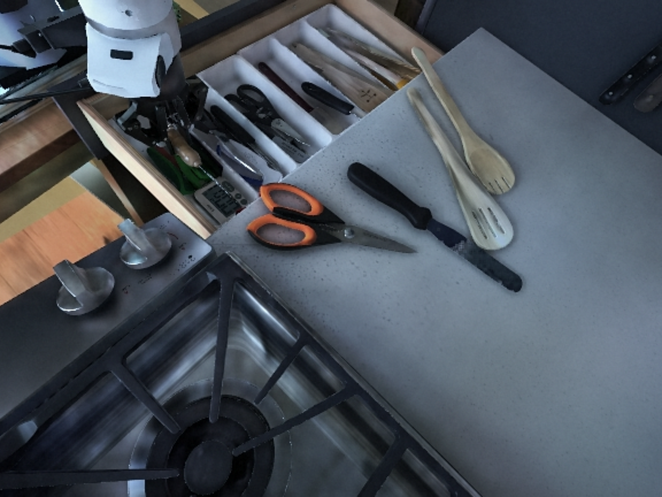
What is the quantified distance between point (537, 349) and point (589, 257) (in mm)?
175

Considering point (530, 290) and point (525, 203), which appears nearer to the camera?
point (530, 290)

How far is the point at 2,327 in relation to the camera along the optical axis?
0.357m

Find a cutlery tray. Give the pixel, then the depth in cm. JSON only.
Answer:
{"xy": [259, 52], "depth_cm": 73.9}

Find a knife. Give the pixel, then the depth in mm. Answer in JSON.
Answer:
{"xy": [622, 86], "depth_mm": 580}

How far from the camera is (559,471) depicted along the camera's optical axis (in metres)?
0.382

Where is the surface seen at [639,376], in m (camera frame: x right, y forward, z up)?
(0.391, 0.441, -0.162)

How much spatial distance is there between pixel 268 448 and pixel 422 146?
448mm

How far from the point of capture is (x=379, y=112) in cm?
55.1

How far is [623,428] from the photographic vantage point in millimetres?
412

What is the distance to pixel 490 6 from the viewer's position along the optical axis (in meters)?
0.662

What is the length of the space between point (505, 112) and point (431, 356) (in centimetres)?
44.2

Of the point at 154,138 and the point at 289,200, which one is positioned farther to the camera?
the point at 154,138

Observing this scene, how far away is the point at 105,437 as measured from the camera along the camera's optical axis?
1.158 ft

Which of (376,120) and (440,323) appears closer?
(440,323)

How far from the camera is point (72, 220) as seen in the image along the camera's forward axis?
1318mm

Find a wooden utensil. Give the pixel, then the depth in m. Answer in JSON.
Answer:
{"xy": [472, 190], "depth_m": 0.510}

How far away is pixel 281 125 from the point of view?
68.0cm

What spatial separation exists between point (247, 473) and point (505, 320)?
1.123 ft

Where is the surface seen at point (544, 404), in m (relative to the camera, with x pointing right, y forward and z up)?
(0.249, 0.408, -0.182)
